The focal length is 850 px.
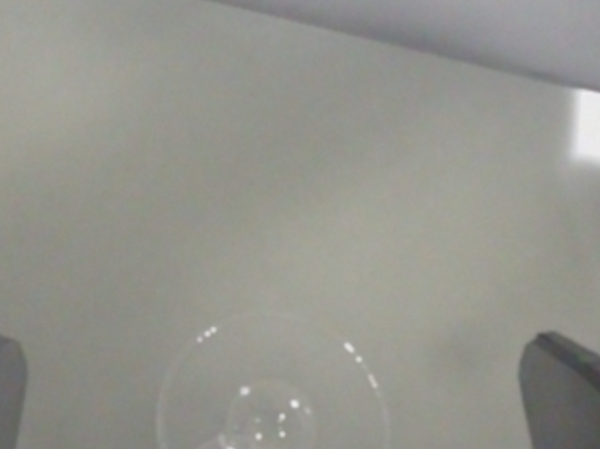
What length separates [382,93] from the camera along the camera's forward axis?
499mm

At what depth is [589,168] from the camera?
0.493m

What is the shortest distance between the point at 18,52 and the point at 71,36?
0.032 m

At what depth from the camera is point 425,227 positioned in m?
0.461

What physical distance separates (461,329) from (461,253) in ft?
0.141

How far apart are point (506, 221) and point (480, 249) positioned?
2.4 cm

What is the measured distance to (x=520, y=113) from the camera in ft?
1.658

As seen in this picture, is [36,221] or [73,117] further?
[73,117]

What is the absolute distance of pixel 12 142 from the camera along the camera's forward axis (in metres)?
0.450

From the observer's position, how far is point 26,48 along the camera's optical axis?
1.574 ft

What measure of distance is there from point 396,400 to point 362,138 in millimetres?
148

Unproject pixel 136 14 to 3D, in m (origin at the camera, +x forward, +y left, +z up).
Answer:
(0.502, 0.098, 0.126)

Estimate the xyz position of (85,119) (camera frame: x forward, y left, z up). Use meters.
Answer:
(0.463, 0.119, 0.058)

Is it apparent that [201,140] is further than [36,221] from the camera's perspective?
Yes

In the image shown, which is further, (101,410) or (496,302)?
(496,302)

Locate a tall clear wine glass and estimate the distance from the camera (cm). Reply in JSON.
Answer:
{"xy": [311, 414], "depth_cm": 21.3}

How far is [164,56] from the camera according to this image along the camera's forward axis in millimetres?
490

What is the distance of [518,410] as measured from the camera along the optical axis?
0.421 metres
